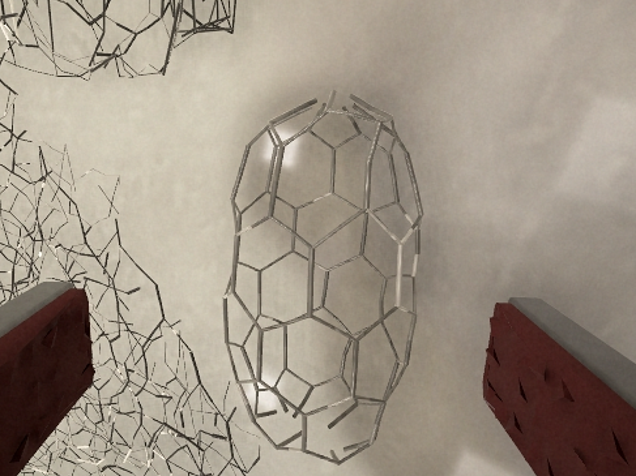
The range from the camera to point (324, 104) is 9 cm.
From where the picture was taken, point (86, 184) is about 15 cm away.
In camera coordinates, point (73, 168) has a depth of 15 cm.
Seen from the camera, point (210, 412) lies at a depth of 14 cm.
